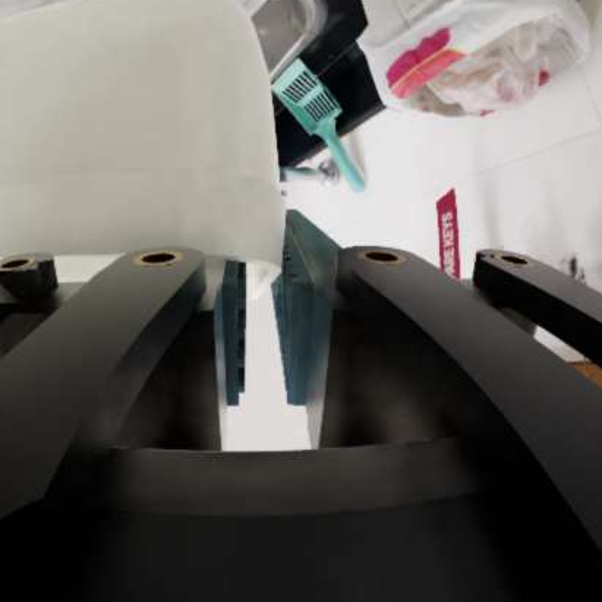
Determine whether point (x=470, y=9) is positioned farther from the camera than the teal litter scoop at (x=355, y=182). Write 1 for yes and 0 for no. 0
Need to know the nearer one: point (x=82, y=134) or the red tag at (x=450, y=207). Point (x=82, y=134)
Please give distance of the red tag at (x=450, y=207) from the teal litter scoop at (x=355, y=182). 21.0 cm
